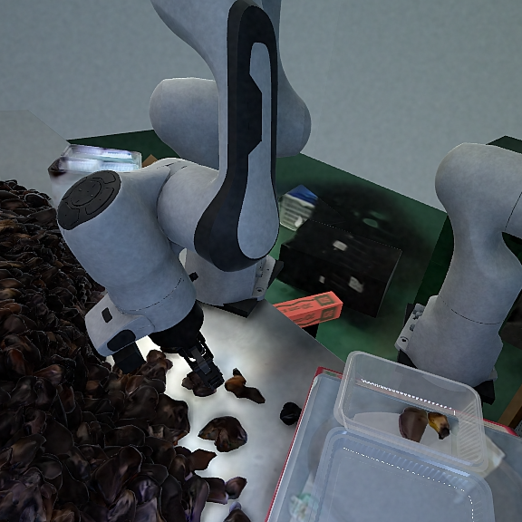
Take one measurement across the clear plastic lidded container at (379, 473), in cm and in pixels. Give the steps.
Real size ≈ 18.3 cm
Opposite edges: (326, 436), (484, 436)
Size in pixels = 484 - 326 = 158 px
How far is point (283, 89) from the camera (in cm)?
62.6
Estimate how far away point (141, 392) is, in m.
0.587
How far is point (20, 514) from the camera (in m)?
0.359
